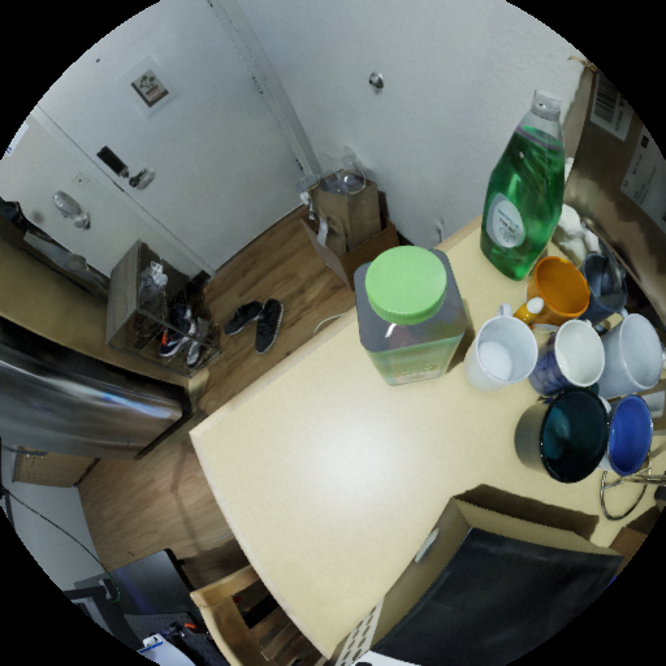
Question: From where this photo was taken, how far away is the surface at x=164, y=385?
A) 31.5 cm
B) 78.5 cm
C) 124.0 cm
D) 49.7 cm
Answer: C) 124.0 cm

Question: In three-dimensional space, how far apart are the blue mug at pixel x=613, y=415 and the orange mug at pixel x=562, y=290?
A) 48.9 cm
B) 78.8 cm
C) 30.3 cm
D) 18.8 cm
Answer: D) 18.8 cm

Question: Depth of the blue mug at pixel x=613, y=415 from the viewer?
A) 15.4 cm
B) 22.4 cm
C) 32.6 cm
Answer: A) 15.4 cm

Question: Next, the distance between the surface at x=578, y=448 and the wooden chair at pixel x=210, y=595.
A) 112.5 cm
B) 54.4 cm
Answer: B) 54.4 cm

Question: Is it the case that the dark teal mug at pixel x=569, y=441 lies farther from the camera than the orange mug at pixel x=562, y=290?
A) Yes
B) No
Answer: B) No

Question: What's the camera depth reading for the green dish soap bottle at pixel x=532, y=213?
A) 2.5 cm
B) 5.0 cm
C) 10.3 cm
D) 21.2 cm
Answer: D) 21.2 cm

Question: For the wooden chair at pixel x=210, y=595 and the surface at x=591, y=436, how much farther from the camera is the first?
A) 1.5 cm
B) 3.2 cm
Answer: B) 3.2 cm

